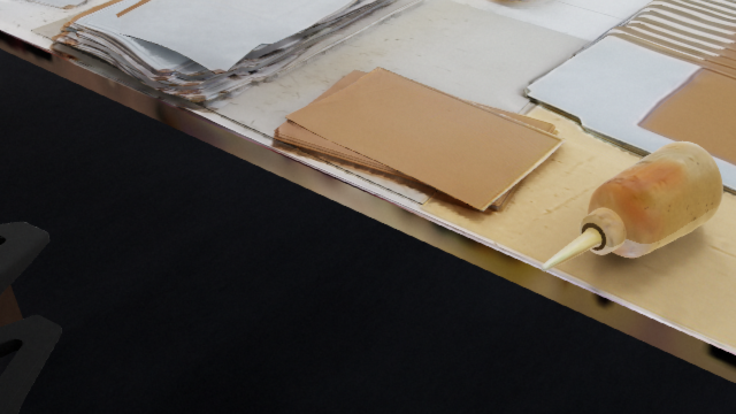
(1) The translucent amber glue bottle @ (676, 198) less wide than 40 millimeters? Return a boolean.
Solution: false
